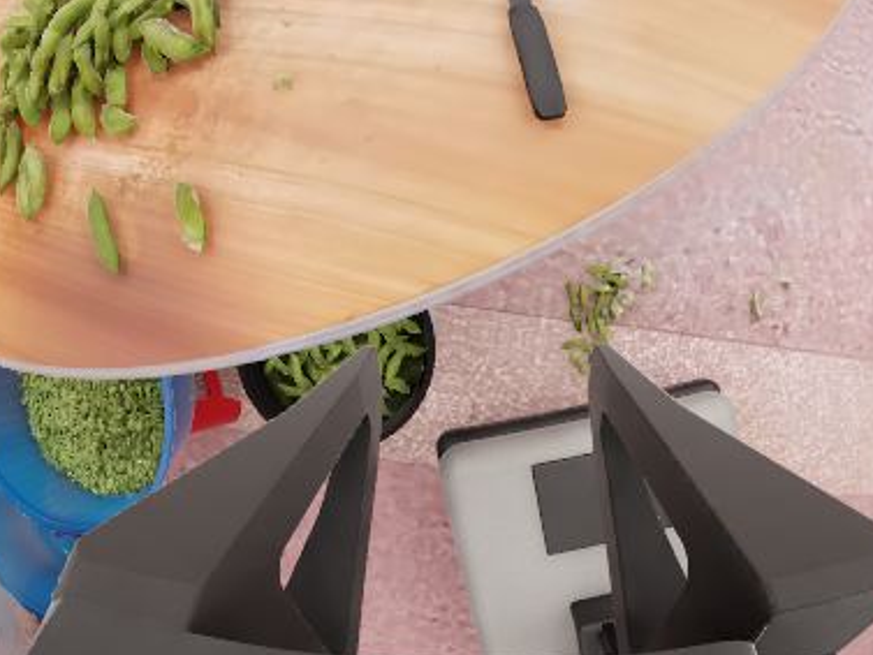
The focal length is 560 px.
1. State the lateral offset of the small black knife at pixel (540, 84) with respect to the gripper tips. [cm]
Right 2.5 cm
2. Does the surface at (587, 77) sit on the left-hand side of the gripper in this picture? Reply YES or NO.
NO
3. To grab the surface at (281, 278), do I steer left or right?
Left
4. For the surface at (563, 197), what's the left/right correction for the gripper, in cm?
Right 3.5 cm
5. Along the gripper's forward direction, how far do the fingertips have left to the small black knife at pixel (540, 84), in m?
0.158 m
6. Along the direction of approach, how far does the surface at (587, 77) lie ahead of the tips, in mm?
170 mm
